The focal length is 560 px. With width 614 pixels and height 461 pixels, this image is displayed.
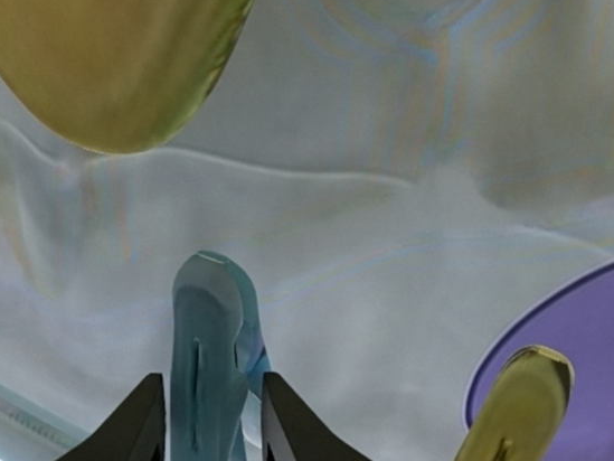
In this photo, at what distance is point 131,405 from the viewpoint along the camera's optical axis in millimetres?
89

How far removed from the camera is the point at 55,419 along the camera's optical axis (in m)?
0.139

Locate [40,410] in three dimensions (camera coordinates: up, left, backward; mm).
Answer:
(-52, 73, -140)

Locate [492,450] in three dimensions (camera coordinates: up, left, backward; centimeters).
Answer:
(-3.8, -3.4, -9.1)

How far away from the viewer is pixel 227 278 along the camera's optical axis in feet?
0.322

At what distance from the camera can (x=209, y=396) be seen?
0.105 metres

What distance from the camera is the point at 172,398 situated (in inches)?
4.38

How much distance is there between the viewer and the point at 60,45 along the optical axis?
0.196 ft

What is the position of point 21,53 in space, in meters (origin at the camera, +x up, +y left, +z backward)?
(0.023, 0.037, -0.065)

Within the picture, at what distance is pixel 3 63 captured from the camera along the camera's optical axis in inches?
2.72

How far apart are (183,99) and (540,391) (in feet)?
0.237

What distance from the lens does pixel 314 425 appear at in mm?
84

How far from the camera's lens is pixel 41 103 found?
69 millimetres

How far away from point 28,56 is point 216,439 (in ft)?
0.262
